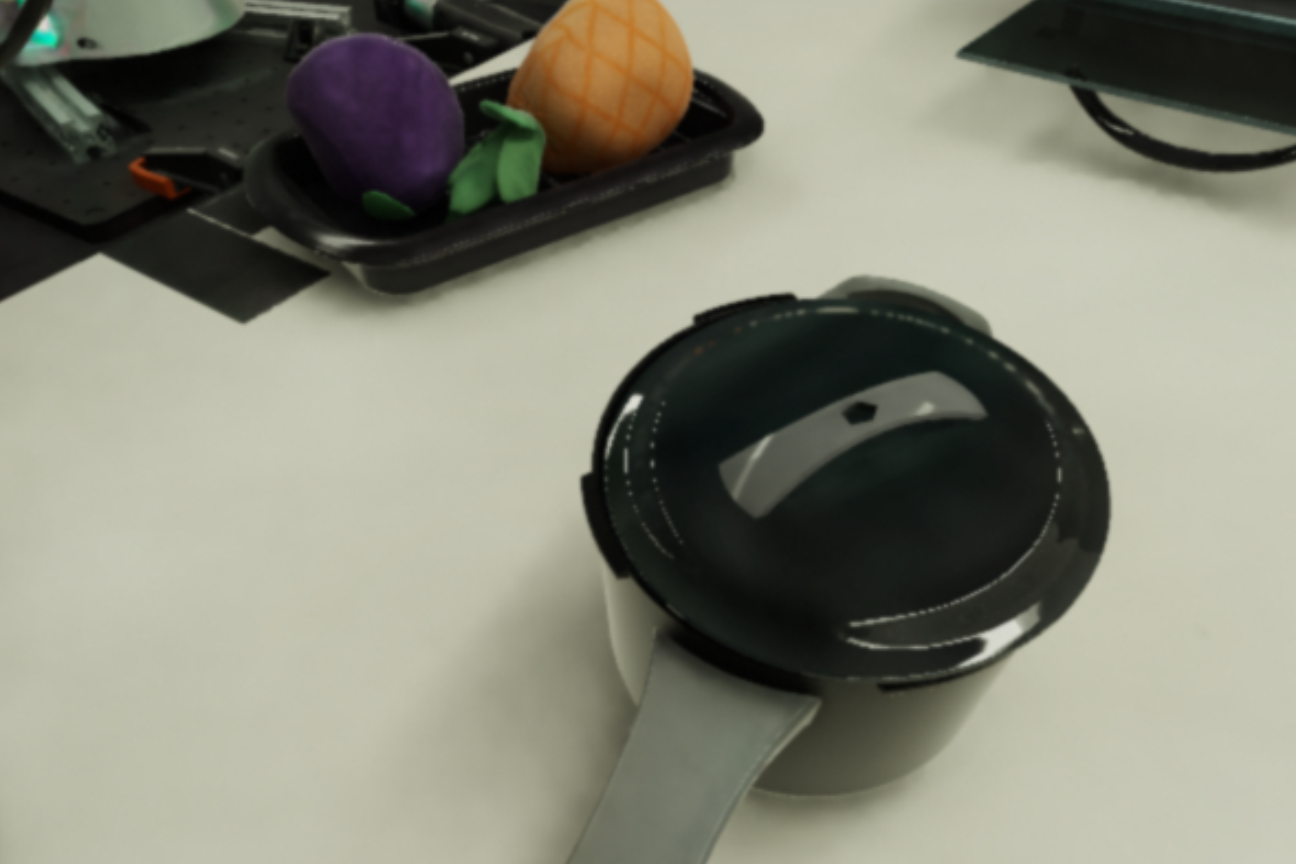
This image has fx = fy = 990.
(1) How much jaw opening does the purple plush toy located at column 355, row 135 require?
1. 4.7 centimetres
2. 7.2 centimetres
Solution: 2
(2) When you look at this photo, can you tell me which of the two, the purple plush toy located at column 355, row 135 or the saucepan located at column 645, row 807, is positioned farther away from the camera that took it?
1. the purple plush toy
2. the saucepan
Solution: 1
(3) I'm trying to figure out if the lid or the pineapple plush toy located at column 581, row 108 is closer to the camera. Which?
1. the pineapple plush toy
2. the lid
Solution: 2
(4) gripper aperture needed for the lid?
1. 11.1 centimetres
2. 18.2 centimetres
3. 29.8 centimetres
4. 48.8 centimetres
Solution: 1
